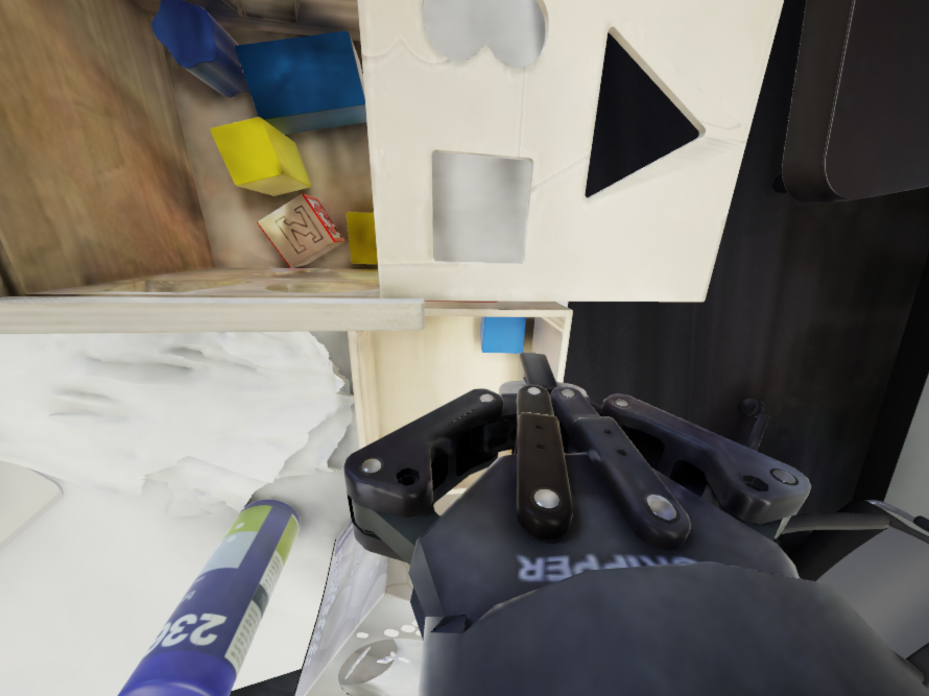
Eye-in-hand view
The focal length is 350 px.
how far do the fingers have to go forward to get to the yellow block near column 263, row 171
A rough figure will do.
4 centimeters.
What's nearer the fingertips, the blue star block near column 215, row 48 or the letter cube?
The letter cube.
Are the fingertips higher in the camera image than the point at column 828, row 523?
Yes.
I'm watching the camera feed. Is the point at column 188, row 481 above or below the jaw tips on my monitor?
Below.
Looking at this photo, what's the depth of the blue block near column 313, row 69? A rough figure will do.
17 centimeters.
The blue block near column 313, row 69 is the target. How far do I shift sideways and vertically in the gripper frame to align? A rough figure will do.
Left 10 centimeters, up 13 centimeters.
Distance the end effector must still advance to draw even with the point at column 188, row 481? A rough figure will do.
6 centimeters.
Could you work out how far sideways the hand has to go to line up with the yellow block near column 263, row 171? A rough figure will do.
Left 13 centimeters.
